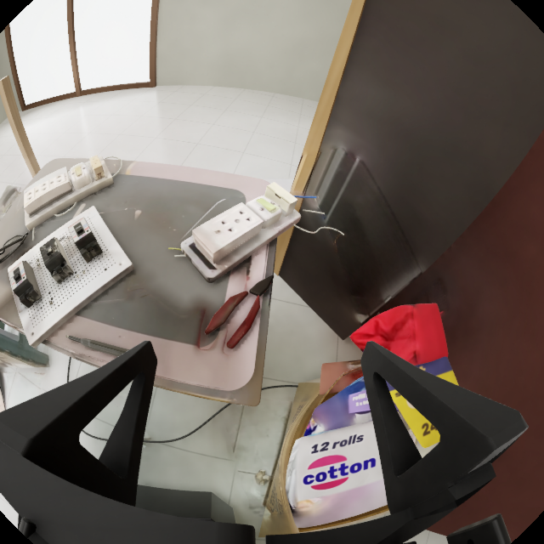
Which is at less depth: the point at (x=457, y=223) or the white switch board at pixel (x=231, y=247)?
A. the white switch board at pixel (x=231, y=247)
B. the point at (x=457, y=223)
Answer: A. the white switch board at pixel (x=231, y=247)
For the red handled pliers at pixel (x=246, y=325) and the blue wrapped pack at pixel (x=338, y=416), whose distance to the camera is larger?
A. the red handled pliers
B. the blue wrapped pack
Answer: B. the blue wrapped pack
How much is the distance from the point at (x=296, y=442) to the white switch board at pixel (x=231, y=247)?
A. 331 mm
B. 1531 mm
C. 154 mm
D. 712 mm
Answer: A. 331 mm
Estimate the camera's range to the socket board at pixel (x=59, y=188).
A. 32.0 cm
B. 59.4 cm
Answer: A. 32.0 cm
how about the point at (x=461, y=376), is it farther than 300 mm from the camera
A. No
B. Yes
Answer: B. Yes
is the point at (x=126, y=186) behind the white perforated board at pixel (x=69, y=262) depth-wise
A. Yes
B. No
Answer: A. Yes
